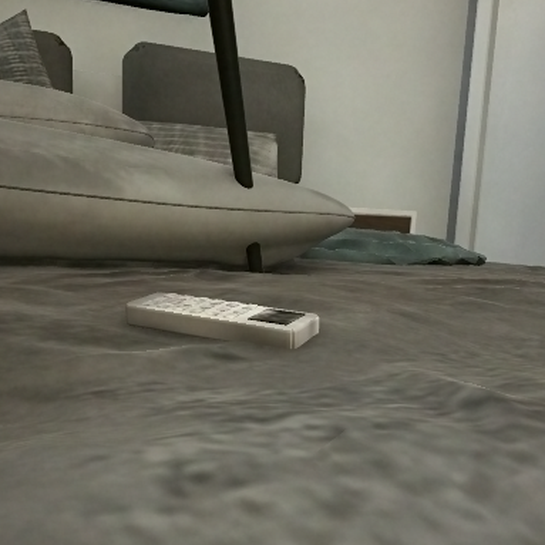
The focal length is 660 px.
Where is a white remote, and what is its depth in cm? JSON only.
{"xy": [266, 327], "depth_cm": 42.6}
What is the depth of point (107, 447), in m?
0.239
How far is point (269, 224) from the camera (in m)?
0.836
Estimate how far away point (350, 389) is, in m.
0.346
